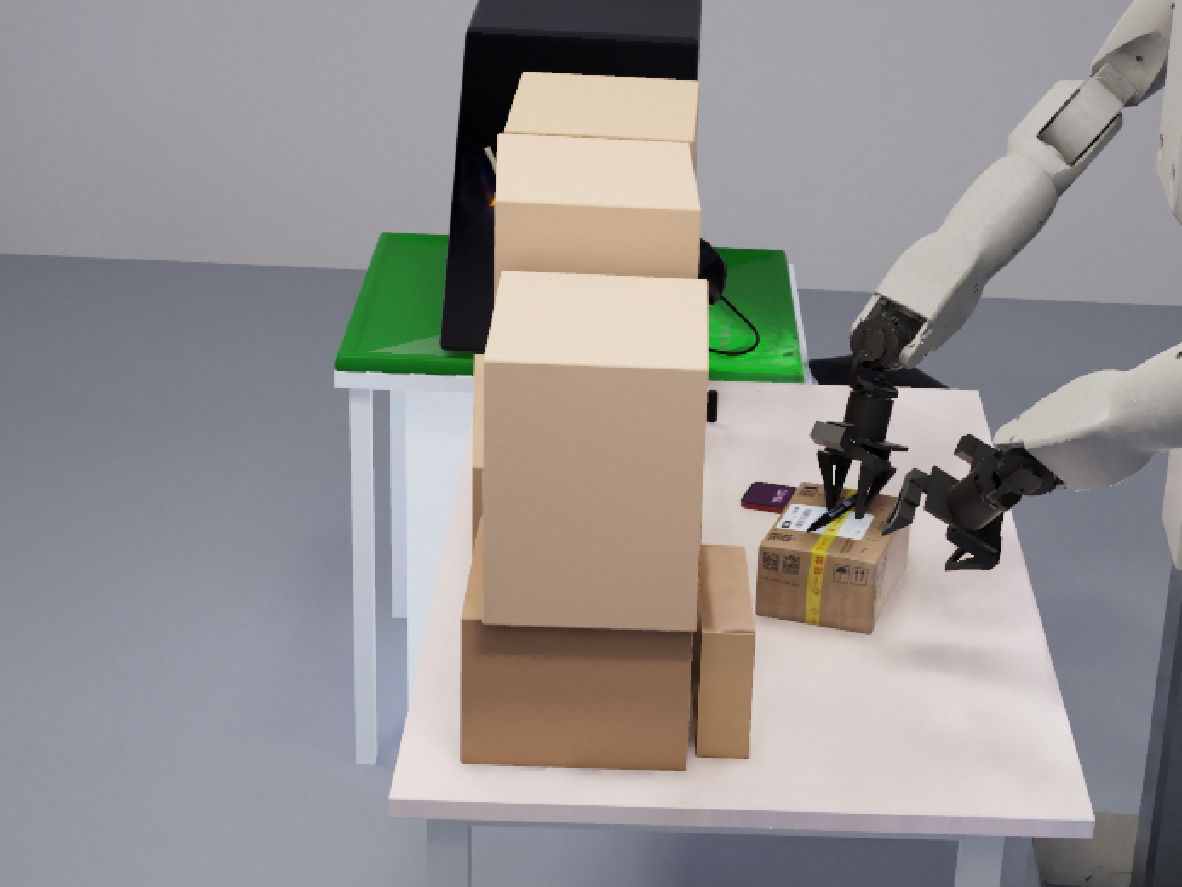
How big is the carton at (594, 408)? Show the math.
Actual size ~ 39.6 cm
Opposite edges: (587, 627), (599, 274)
Apparent size = sqrt((599 - 587)**2 + (627 - 274)**2) = 353 px
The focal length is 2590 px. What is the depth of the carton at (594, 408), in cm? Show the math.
Distance from the camera = focal length * actual size / apparent size = 2590 * 39.6 / 353 = 290.5 cm
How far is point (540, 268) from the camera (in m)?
2.920
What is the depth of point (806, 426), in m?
3.775
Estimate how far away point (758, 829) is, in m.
2.906
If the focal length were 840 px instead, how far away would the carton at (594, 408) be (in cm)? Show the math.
Distance from the camera = focal length * actual size / apparent size = 840 * 39.6 / 353 = 94.2 cm
